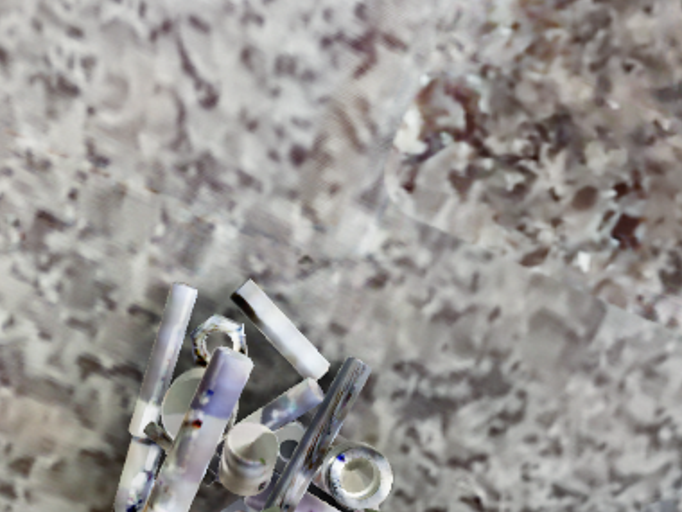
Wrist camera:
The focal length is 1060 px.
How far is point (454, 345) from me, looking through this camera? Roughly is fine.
about 0.27 metres
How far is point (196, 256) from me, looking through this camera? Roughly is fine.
about 0.26 metres
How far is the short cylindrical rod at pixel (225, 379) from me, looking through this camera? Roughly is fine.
about 0.25 metres
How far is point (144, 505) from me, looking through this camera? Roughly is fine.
about 0.26 metres
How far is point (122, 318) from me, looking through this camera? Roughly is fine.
about 0.26 metres
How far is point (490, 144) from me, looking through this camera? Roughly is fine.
about 0.27 metres
